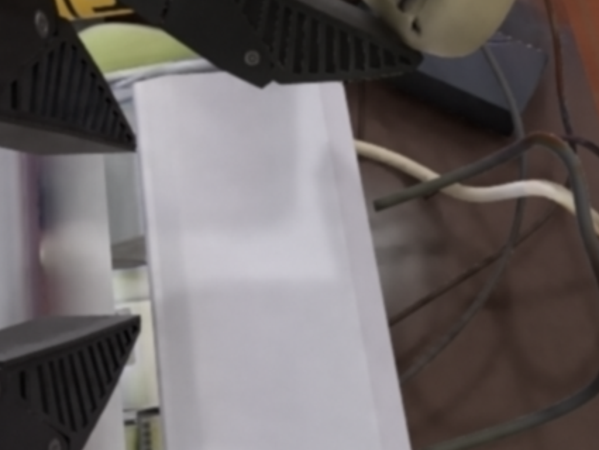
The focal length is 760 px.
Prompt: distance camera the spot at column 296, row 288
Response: About 28.6 centimetres from the camera.

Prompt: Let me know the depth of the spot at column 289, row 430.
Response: The depth is 26.8 centimetres.

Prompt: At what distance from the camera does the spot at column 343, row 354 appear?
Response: Depth: 27.9 centimetres.

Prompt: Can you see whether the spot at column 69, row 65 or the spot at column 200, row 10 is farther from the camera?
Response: The spot at column 200, row 10 is further away.

